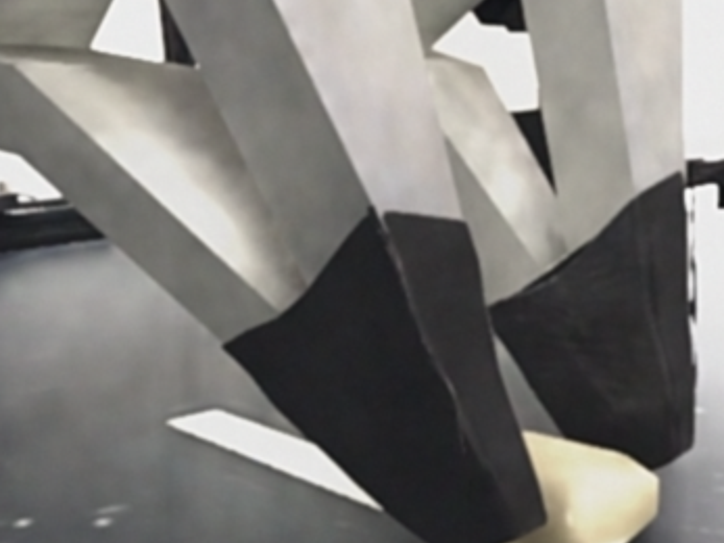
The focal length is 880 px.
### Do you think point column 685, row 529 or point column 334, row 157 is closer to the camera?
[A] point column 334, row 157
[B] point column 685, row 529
[A]

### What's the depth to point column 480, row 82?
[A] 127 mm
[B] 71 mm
[A]

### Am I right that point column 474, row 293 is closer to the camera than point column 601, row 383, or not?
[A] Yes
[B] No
[A]

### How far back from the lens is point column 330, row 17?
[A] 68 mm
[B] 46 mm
[A]

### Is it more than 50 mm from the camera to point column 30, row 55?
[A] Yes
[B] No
[A]

